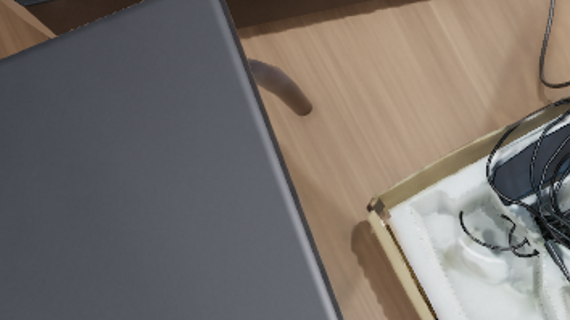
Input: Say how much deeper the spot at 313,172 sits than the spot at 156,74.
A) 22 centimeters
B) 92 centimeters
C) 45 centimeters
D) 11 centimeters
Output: C
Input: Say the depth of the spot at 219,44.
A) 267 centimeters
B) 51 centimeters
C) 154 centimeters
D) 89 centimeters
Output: C
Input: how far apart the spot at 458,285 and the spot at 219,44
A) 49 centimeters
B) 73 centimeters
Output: A
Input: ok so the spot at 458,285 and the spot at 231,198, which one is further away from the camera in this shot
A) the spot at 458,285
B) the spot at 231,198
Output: A
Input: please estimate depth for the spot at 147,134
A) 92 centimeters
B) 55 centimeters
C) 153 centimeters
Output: C
